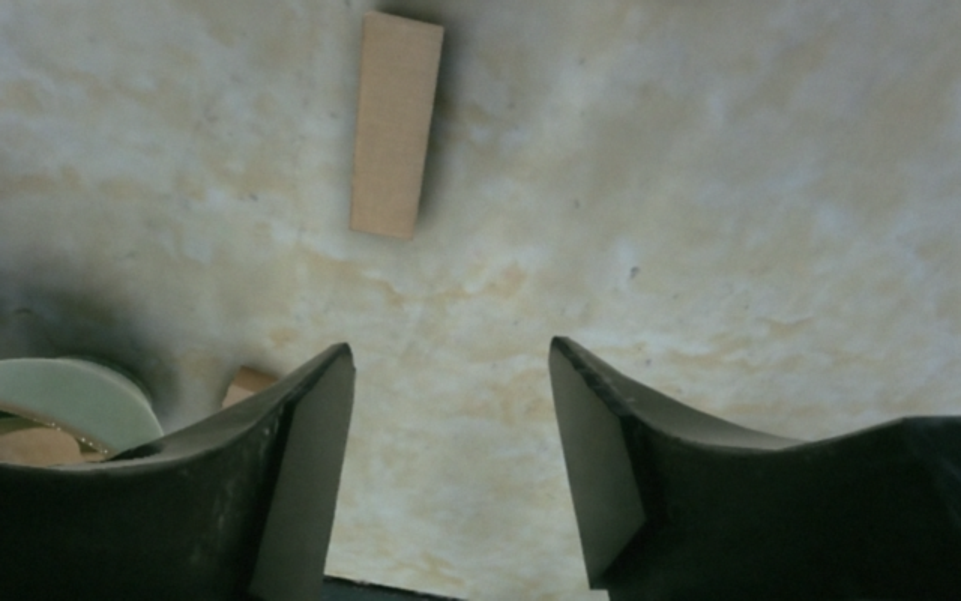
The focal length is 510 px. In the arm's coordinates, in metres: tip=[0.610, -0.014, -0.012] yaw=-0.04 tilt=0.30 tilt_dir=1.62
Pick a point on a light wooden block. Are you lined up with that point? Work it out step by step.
Light wooden block: pixel (389, 119)
Where the gripper would land: (456, 209)
Offset right in the picture: about -0.022 m
Offset up in the picture: about 0.040 m
Picture right, in the arm's axes = (cos(yaw), sin(yaw)) = (cos(-0.04), sin(-0.04)) = (0.999, -0.040)
Picture up, in the arm's axes = (-sin(yaw), cos(yaw)) = (0.040, 0.999)
Move = offset right * picture right + offset up * picture up = -0.022 * (0.999, -0.040) + 0.040 * (0.040, 0.999) = (-0.020, 0.041) m
Target = tip + move = (0.610, -0.014) + (-0.020, 0.041) = (0.590, 0.027) m
Distance to move = sqrt((-0.020)^2 + 0.041^2) = 0.046 m
Lined up (within 0.02 m)? 0.046 >= 0.02, so no
